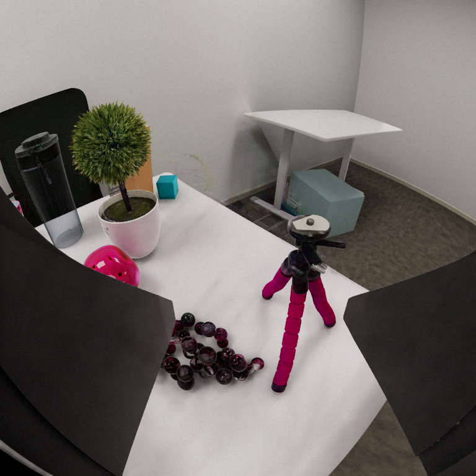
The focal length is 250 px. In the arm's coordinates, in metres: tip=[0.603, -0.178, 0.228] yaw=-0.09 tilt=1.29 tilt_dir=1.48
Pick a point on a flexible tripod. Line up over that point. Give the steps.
Flexible tripod: at (308, 225)
Where the gripper would land: (244, 406)
Gap right in the picture: about 0.043 m
Gap up in the picture: about 0.088 m
Picture right, in the arm's axes = (cos(yaw), sin(yaw)) = (cos(-0.09), sin(-0.09)) = (0.996, -0.090)
Picture up, in the arm's axes = (-sin(yaw), cos(yaw)) = (0.090, 0.996)
Move = gap right * picture right + gap up * picture up = 0.043 * (0.996, -0.090) + 0.088 * (0.090, 0.996) = (0.051, 0.084) m
Goal = tip + move = (0.603, -0.178) + (0.051, 0.084) = (0.654, -0.094) m
Length of the move = sqrt(0.051^2 + 0.084^2) = 0.098 m
Lined up before moving (within 0.02 m)? 0.098 >= 0.02, so no
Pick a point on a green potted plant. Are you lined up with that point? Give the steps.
Green potted plant: at (101, 134)
Where the gripper would land: (244, 406)
Gap right in the picture: about -0.167 m
Gap up in the picture: about 0.198 m
Picture right, in the arm's axes = (cos(yaw), sin(yaw)) = (cos(-0.09), sin(-0.09)) = (0.996, -0.090)
Picture up, in the arm's axes = (-sin(yaw), cos(yaw)) = (0.090, 0.996)
Move = gap right * picture right + gap up * picture up = -0.167 * (0.996, -0.090) + 0.198 * (0.090, 0.996) = (-0.149, 0.212) m
Goal = tip + move = (0.603, -0.178) + (-0.149, 0.212) = (0.454, 0.034) m
Length of the move = sqrt((-0.149)^2 + 0.212^2) = 0.259 m
Lined up (within 0.02 m)? 0.259 >= 0.02, so no
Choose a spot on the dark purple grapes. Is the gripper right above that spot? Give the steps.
Dark purple grapes: at (201, 359)
Where the gripper would land: (244, 406)
Gap right in the picture: about -0.043 m
Gap up in the picture: about 0.037 m
Picture right, in the arm's axes = (cos(yaw), sin(yaw)) = (cos(-0.09), sin(-0.09)) = (0.996, -0.090)
Picture up, in the arm's axes = (-sin(yaw), cos(yaw)) = (0.090, 0.996)
Move = gap right * picture right + gap up * picture up = -0.043 * (0.996, -0.090) + 0.037 * (0.090, 0.996) = (-0.039, 0.041) m
Goal = tip + move = (0.603, -0.178) + (-0.039, 0.041) = (0.564, -0.137) m
Length of the move = sqrt((-0.039)^2 + 0.041^2) = 0.057 m
Lined up (within 0.02 m)? 0.057 >= 0.02, so no
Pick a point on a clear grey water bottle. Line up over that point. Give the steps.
Clear grey water bottle: at (57, 211)
Where the gripper would land: (244, 406)
Gap right in the picture: about -0.321 m
Gap up in the picture: about 0.238 m
Picture right, in the arm's axes = (cos(yaw), sin(yaw)) = (cos(-0.09), sin(-0.09)) = (0.996, -0.090)
Picture up, in the arm's axes = (-sin(yaw), cos(yaw)) = (0.090, 0.996)
Move = gap right * picture right + gap up * picture up = -0.321 * (0.996, -0.090) + 0.238 * (0.090, 0.996) = (-0.298, 0.266) m
Goal = tip + move = (0.603, -0.178) + (-0.298, 0.266) = (0.305, 0.088) m
Length of the move = sqrt((-0.298)^2 + 0.266^2) = 0.399 m
Lined up before moving (within 0.02 m)? 0.399 >= 0.02, so no
